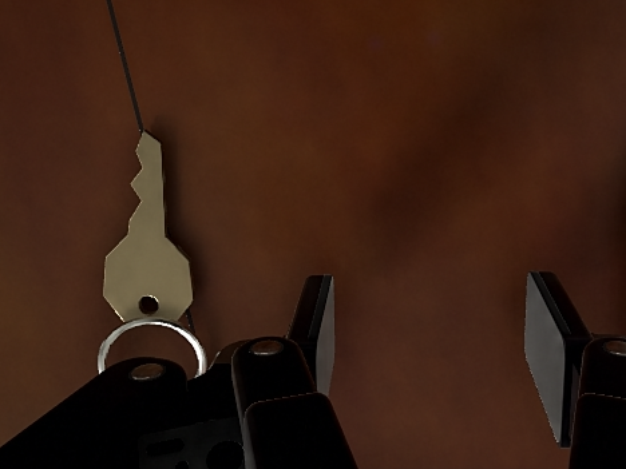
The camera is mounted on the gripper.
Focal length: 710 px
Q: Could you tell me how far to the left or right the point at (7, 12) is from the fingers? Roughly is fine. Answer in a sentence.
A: The horizontal offset in the image from the tool tip to the point at (7, 12) is 4 in to the left.
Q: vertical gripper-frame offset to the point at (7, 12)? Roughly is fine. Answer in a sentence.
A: In the wrist view, the vertical jog that puts the tool tip in line with the point at (7, 12) is 3 in up.
